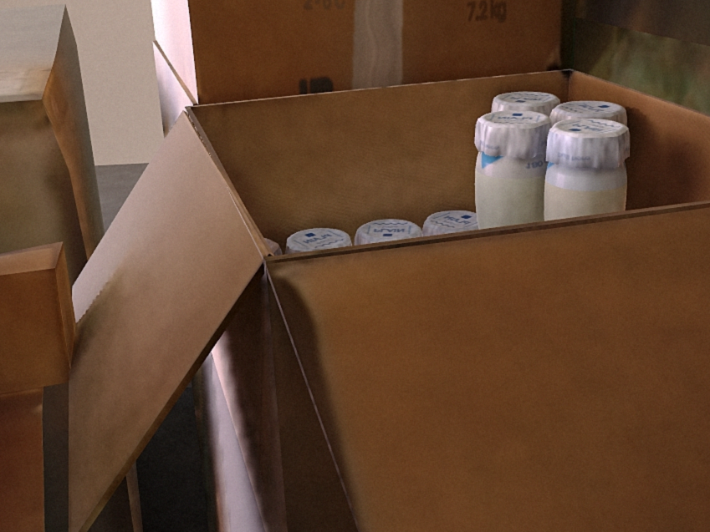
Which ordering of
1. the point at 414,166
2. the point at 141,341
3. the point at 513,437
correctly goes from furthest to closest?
the point at 414,166 → the point at 141,341 → the point at 513,437

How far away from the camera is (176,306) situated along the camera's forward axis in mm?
454

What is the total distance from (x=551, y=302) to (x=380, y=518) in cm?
12.6

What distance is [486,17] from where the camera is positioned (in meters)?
0.78

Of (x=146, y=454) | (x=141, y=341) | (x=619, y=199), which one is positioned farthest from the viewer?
(x=146, y=454)

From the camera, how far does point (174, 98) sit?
2.997 feet

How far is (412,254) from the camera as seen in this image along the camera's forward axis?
1.305 ft

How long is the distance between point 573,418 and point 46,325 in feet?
1.08

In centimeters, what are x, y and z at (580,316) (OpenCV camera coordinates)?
(9.8, 2.2, 39.1)

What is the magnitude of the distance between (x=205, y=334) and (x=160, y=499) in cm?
120.2

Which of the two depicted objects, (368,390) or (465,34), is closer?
(368,390)

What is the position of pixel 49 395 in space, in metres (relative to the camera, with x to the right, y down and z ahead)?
(-0.331, 0.140, 0.975)

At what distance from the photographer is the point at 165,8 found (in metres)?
0.91

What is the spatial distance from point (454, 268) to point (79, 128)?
34.17 inches

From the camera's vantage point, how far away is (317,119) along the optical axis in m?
0.71

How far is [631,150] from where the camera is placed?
2.260 feet

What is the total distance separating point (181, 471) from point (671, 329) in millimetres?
1318

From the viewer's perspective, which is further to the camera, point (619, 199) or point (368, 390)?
point (619, 199)

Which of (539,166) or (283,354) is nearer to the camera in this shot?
(283,354)

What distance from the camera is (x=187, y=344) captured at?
1.355 ft

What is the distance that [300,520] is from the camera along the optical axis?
1.432 ft

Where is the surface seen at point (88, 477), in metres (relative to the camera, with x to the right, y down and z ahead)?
(-0.128, 0.102, 0.433)

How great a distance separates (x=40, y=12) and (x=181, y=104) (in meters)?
0.68
